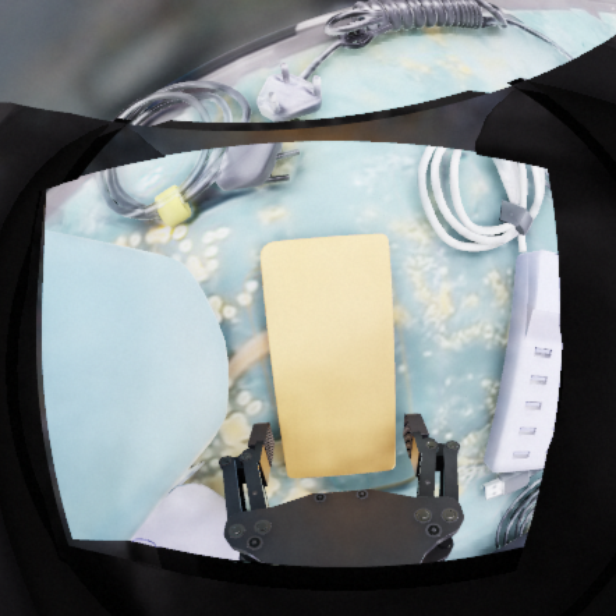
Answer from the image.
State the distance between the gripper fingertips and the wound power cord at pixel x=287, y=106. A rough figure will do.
18 cm
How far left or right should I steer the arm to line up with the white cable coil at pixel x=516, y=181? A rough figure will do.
right by 10 cm
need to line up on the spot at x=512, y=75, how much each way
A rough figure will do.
right by 13 cm, then up by 22 cm
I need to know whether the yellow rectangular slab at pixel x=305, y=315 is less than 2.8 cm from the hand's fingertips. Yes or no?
no
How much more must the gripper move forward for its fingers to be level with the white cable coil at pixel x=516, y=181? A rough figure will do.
5 cm
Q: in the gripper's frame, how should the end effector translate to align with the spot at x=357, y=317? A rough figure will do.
right by 1 cm, then up by 5 cm
